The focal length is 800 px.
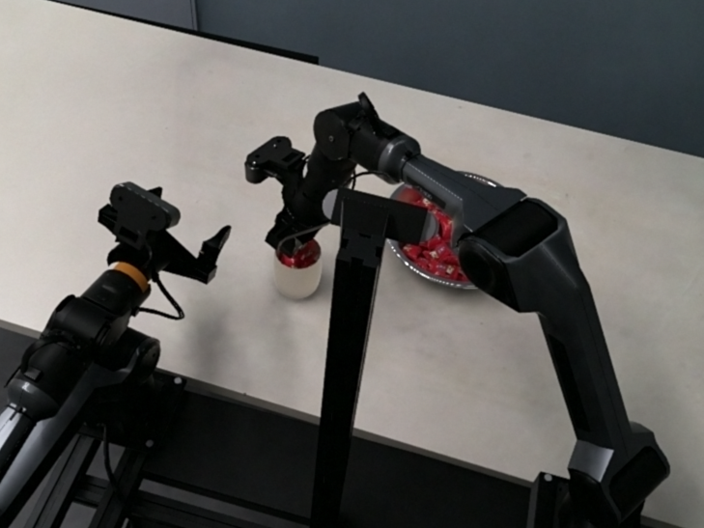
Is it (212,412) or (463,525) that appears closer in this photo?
(463,525)

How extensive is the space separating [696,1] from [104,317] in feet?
4.09

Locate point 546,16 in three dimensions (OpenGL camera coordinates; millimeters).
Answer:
(390, 498, -1612)

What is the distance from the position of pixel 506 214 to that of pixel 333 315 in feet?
0.86

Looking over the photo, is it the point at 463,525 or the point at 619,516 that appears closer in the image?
the point at 619,516

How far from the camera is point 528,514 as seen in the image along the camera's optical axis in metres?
0.99

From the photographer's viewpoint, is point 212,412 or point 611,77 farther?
point 611,77

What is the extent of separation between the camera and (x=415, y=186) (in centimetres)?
84.4

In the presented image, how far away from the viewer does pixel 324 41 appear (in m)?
1.81

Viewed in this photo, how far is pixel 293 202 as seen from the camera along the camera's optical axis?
40.24 inches

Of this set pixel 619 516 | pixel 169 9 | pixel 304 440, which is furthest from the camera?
pixel 169 9

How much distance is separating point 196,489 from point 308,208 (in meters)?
0.38

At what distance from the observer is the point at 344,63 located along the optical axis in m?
1.84

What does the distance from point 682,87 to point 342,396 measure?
1.25m

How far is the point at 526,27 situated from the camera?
1642 mm

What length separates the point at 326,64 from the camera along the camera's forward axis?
1.86 metres

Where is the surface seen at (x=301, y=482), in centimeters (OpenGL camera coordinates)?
(-6.4, -27.5, -101.0)

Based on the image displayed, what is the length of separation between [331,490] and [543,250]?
348 mm

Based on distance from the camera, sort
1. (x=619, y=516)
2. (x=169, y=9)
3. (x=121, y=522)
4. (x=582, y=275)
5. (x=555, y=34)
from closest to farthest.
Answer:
1. (x=582, y=275)
2. (x=619, y=516)
3. (x=121, y=522)
4. (x=555, y=34)
5. (x=169, y=9)

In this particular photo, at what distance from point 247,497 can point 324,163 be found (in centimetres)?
42.3

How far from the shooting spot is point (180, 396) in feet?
3.46

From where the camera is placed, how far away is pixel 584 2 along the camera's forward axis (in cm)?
156.6

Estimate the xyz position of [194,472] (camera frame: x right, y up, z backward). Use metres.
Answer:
(-0.199, -0.263, -1.006)
